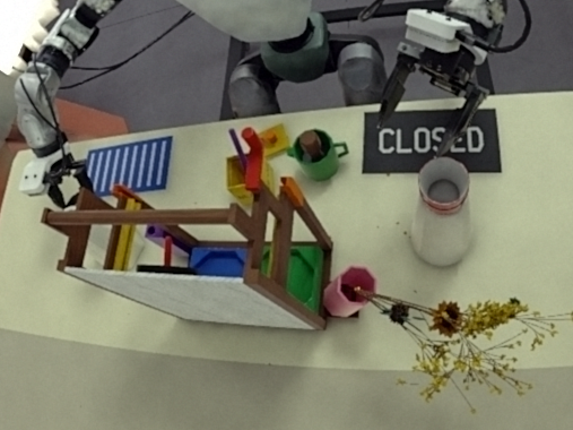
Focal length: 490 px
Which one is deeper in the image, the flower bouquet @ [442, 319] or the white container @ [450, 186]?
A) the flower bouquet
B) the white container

B) the white container

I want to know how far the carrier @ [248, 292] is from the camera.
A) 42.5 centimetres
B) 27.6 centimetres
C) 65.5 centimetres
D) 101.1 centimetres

A) 42.5 centimetres

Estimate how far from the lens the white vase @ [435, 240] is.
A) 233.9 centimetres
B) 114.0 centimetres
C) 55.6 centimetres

C) 55.6 centimetres

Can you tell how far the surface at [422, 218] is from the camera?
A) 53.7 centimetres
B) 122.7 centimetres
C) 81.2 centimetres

A) 53.7 centimetres

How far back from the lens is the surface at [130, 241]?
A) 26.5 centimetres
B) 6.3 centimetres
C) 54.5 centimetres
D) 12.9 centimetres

C) 54.5 centimetres

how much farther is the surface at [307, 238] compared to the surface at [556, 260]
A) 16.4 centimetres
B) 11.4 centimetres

B) 11.4 centimetres

